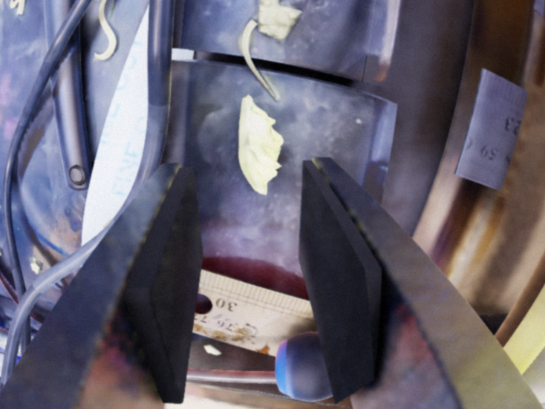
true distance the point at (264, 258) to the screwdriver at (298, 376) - 4.2 centimeters
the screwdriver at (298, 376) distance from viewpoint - 9.0 centimeters
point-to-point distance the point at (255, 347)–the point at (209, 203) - 5.8 centimeters
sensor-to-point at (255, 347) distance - 11.6 centimeters
